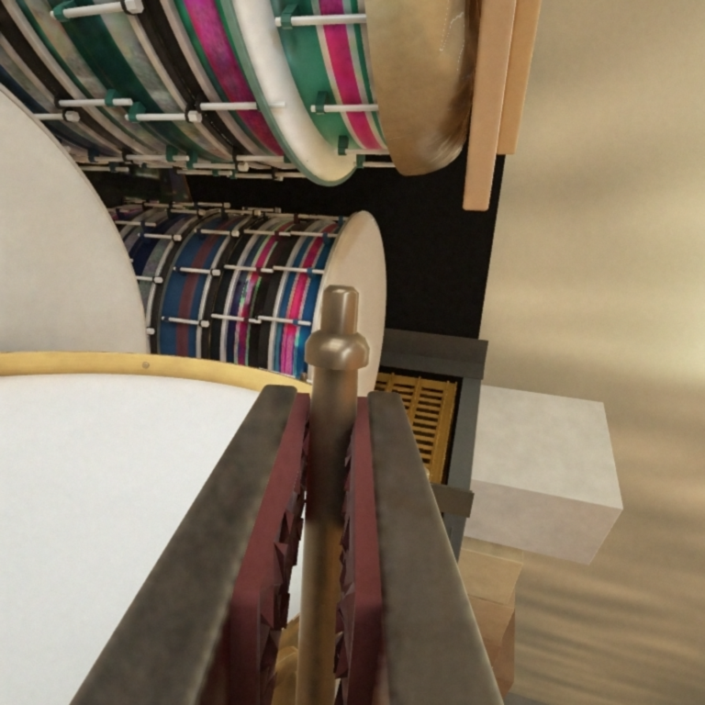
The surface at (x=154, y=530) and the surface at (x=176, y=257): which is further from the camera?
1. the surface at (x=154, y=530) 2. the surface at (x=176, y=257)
2
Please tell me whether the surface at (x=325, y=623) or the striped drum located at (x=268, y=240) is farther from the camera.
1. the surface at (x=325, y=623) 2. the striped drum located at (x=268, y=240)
2
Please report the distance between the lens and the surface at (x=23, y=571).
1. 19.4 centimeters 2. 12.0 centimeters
2
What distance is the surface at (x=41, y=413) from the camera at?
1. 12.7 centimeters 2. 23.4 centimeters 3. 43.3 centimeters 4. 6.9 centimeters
2
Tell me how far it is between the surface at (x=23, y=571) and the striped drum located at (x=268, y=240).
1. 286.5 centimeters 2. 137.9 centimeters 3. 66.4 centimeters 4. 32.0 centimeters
3
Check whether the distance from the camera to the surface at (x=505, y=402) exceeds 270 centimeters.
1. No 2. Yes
1
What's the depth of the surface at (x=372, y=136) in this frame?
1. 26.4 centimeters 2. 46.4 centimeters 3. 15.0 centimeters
2
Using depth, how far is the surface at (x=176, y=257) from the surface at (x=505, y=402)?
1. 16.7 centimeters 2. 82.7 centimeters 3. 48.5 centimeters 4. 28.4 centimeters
2
